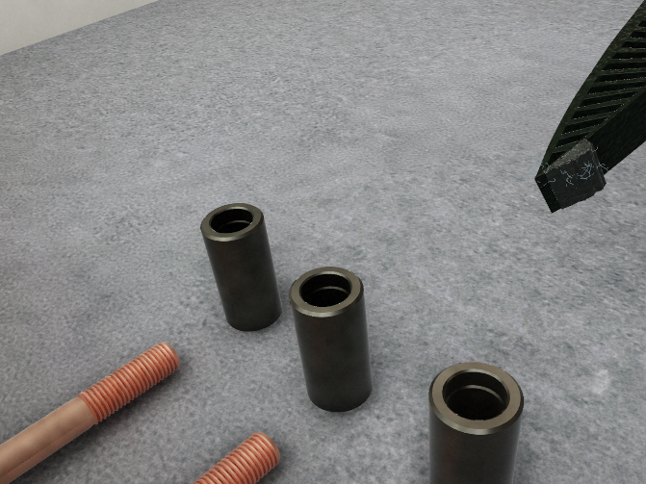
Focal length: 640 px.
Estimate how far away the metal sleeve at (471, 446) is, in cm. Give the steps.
Real size ≈ 1.7 cm
Endpoints: (429, 446), (517, 446)
Apparent size = 517 - 429 = 88 px
Distance from the camera = focal length × real size / apparent size = 640 × 1.7 / 88 = 12.4 cm
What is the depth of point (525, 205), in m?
0.233
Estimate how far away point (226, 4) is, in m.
0.460
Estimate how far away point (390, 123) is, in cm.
29.3
